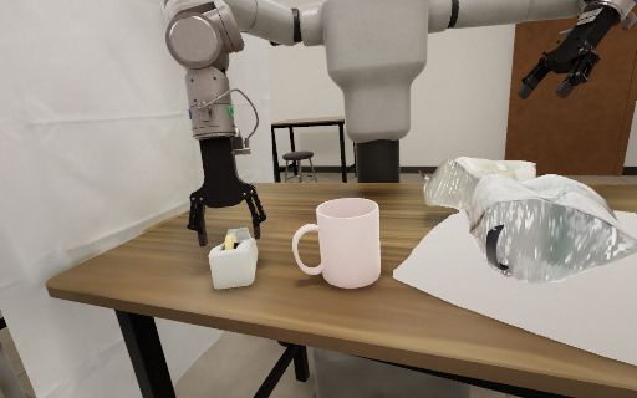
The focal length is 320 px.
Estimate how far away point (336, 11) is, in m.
0.782
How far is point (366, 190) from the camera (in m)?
0.825
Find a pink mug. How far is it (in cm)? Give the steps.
Pixel: (346, 254)
Edge pixels: (292, 244), (379, 242)
Apparent span = √((379 - 292)² + (244 - 242)²) = 87 px
Real span ≈ 11.0 cm
Depth = focal length · real span / apparent span = 320 · 11.0 / 87 = 40.5 cm
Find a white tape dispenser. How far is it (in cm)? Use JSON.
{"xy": [232, 274], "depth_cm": 43.1}
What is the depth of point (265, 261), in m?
0.505
